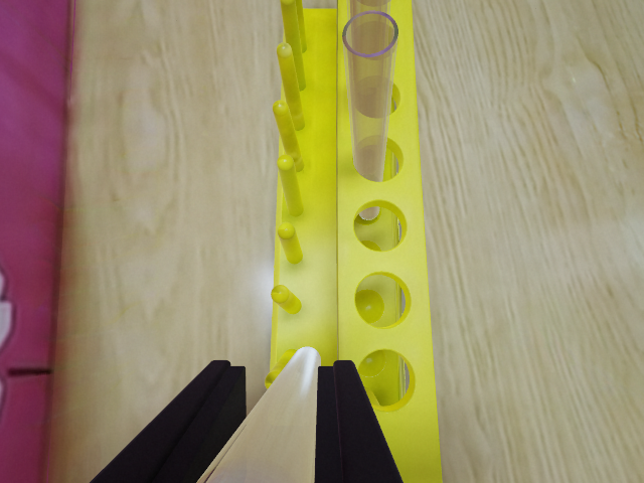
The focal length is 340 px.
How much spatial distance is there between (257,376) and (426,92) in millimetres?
239

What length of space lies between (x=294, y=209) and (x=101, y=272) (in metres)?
0.14

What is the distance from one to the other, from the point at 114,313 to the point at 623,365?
33.2 centimetres

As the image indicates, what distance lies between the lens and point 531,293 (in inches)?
9.03

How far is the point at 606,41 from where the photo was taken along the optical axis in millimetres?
273

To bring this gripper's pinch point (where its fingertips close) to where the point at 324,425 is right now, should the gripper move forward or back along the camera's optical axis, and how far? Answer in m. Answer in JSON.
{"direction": "back", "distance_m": 0.022}

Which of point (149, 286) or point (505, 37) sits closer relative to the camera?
point (149, 286)

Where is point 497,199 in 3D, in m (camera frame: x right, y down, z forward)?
(0.125, -0.030, 0.244)

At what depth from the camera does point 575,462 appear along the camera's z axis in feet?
0.68

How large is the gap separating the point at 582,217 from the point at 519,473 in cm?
17.2

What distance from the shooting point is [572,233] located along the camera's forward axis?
238 mm

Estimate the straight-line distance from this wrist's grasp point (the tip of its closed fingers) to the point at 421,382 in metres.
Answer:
0.09

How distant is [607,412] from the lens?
213 millimetres

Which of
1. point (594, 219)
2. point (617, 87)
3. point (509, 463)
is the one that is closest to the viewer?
point (509, 463)

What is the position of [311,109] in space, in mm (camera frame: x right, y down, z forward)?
(-8, -96, 249)

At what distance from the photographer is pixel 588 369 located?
0.717ft

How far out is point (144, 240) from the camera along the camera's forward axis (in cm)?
23.8

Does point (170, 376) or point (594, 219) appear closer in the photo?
point (170, 376)

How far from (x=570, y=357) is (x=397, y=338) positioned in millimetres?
155

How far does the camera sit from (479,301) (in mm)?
228

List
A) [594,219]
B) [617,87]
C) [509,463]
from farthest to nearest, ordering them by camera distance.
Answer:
[617,87] → [594,219] → [509,463]

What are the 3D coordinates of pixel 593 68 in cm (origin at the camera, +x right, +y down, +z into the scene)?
(21.1, -13.5, 26.7)

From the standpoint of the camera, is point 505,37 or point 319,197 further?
point 505,37

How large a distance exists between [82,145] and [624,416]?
0.41m

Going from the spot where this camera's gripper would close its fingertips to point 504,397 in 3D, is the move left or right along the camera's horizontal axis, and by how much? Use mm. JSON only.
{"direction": "right", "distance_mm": 122}

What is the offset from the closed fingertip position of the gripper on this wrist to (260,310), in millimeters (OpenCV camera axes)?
(-33, 10, 159)

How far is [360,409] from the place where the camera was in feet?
0.16
